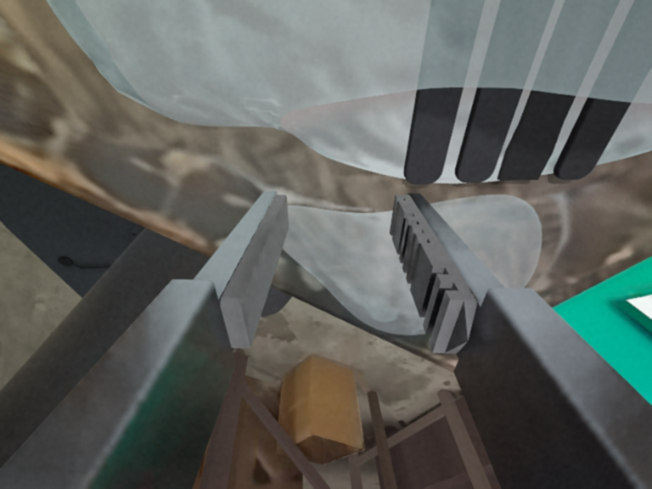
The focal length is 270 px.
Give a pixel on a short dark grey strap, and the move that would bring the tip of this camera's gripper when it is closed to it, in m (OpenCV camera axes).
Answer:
[427, 149], offset (0.039, -0.031, 0.035)

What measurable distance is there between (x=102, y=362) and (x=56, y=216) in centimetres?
76.0

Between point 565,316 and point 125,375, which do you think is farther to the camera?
point 565,316

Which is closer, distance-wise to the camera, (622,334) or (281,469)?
(622,334)

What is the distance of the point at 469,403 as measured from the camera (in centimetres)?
4.0

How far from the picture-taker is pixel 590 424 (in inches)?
0.85

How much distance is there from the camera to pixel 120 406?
2.3 centimetres

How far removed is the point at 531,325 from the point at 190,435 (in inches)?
1.63

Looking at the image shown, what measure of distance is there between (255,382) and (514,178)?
1.862m

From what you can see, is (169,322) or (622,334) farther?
(622,334)

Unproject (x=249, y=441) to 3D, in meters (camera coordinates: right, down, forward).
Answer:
(-0.409, 1.050, 1.426)

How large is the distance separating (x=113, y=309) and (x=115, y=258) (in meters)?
0.322

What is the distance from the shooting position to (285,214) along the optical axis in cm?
7.5

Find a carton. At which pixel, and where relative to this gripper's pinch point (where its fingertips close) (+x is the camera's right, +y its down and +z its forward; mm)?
[333, 412], offset (33, 887, 1325)

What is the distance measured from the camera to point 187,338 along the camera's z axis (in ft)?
0.100

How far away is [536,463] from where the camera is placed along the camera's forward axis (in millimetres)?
27

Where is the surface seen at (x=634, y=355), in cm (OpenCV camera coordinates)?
(16.9, 6.1, 14.7)

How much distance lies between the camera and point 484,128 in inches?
4.34

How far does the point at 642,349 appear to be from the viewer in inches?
5.75
